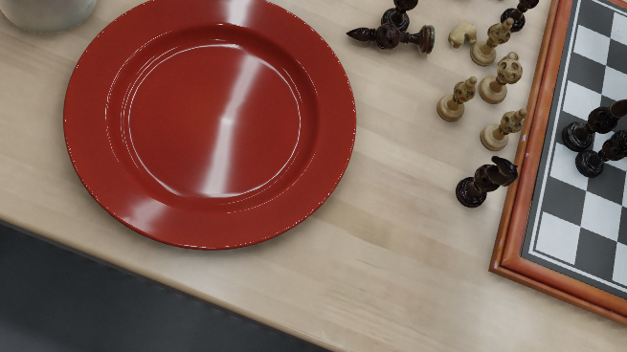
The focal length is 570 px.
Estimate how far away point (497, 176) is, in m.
0.496
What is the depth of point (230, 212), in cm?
49.1
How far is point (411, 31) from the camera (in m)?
0.621
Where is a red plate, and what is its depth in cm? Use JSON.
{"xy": [274, 128], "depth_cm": 54.1}
